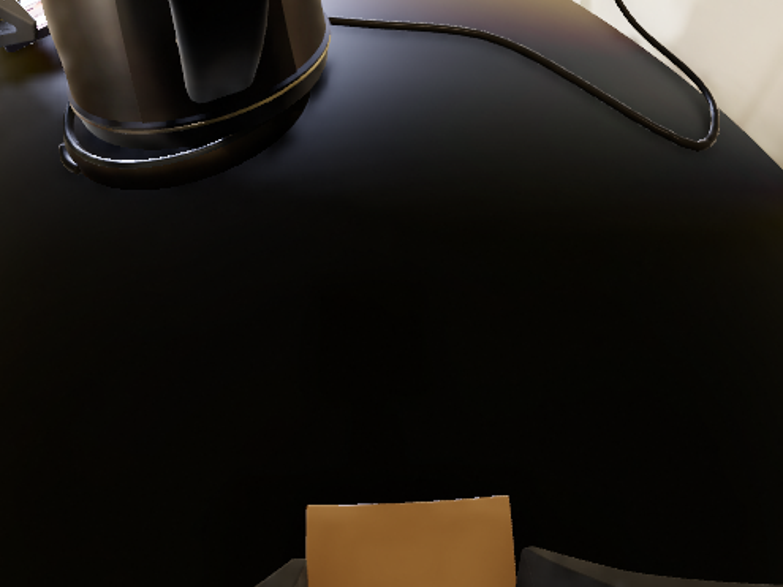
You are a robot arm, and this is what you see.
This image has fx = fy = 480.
1. Where's the kettle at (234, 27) relative to you, gripper frame, all three ways, in mm? Count right and down and forward as positive.
(-50, -142, 46)
2. Determine the left-right offset of the power cord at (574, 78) from the fingertips. Report lengths in mm. Positive means right.
130
3. Along the gripper frame's vertical axis, how far is the power cord from where the gripper points, in mm? Count down as positive.
-191
4. How far away along the pointing direction is the power cord from the gripper fingertips, in mm?
181
